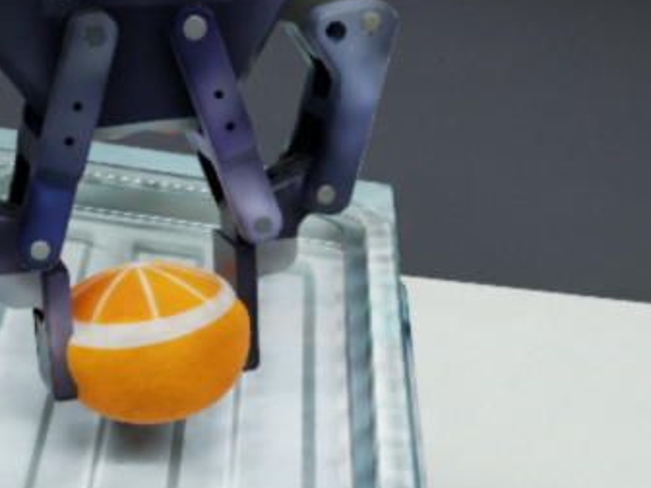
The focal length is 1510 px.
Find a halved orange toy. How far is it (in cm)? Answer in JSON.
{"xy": [140, 370], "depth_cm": 39.2}
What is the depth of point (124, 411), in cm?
40.2
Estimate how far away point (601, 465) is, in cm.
79.4
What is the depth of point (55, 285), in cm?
39.2
